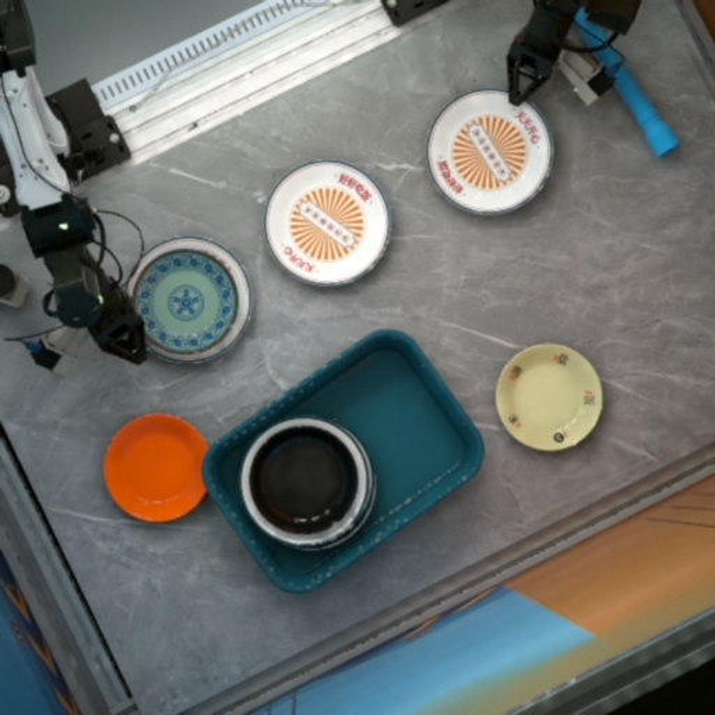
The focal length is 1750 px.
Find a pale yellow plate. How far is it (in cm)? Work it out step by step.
Location: (536, 395)
Endpoints: (548, 343), (548, 451)
Apparent size = 451 - 343 = 108 px
True size ≈ 14.9 cm
Depth = focal length × true size / apparent size = 1750 × 14.9 / 108 = 241.4 cm
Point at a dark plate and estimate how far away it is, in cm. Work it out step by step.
Location: (317, 489)
Endpoints: (248, 480), (358, 480)
Apparent size = 358 - 248 = 110 px
True size ≈ 14.9 cm
Depth = focal length × true size / apparent size = 1750 × 14.9 / 110 = 237.0 cm
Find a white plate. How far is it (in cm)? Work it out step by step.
Location: (486, 136)
Endpoints: (424, 151), (552, 151)
Apparent size = 552 - 424 = 128 px
True size ≈ 17.8 cm
Depth = focal length × true size / apparent size = 1750 × 17.8 / 128 = 243.4 cm
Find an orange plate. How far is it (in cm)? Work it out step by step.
Location: (155, 453)
Endpoints: (153, 521), (157, 414)
Apparent size = √((157 - 153)² + (521 - 414)²) = 107 px
True size ≈ 14.7 cm
Depth = focal length × true size / apparent size = 1750 × 14.7 / 107 = 240.4 cm
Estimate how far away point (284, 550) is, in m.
2.414
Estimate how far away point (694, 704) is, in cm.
316.9
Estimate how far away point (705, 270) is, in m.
2.457
